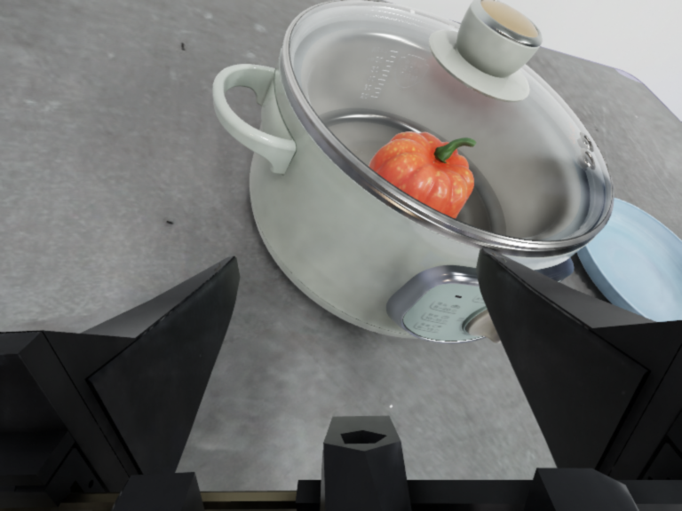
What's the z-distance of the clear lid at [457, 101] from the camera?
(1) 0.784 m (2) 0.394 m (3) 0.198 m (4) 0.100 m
(3) 0.198 m
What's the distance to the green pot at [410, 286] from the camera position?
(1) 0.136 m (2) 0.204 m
(2) 0.204 m
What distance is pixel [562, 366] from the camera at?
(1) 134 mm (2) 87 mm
(2) 87 mm
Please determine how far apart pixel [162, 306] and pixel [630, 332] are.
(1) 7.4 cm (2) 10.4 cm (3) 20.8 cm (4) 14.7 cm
(2) 10.4 cm
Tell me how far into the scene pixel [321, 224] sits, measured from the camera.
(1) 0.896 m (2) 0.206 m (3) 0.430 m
(2) 0.206 m
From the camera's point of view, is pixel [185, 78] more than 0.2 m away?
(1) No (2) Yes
(2) Yes
